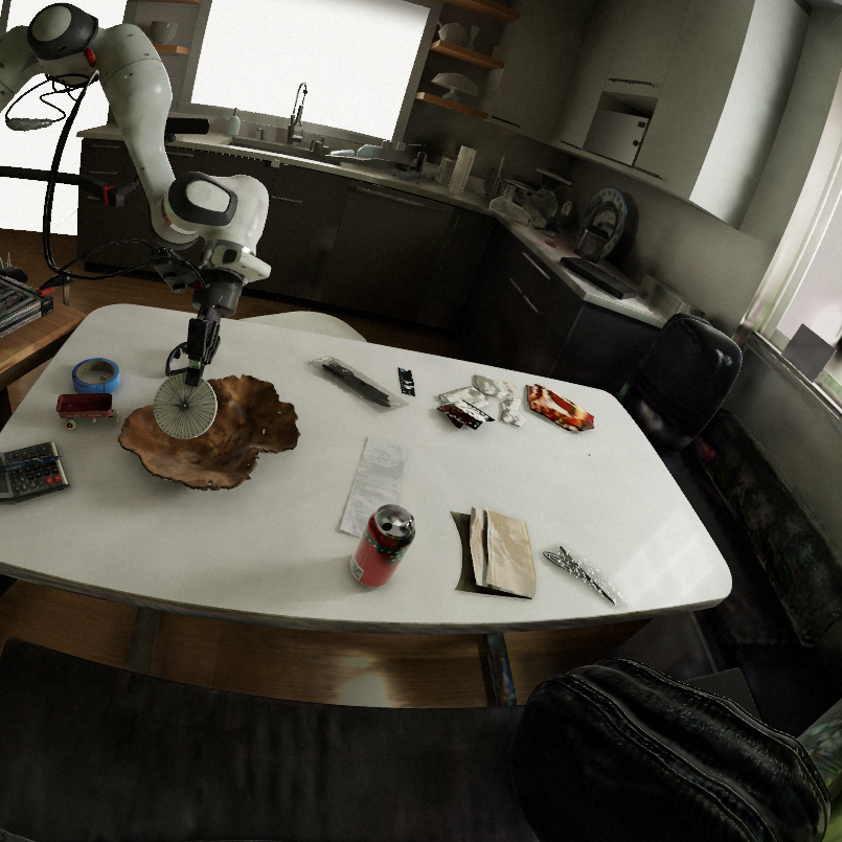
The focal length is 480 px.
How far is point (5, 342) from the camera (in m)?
0.857
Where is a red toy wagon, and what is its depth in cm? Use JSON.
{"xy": [86, 407], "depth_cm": 75.8}
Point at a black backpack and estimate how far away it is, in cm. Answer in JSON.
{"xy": [635, 833], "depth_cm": 32.4}
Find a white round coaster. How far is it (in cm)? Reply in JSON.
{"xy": [194, 418], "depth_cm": 71.7}
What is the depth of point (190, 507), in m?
0.690
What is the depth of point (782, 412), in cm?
133.1
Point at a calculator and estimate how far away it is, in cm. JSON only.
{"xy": [16, 482], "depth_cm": 60.0}
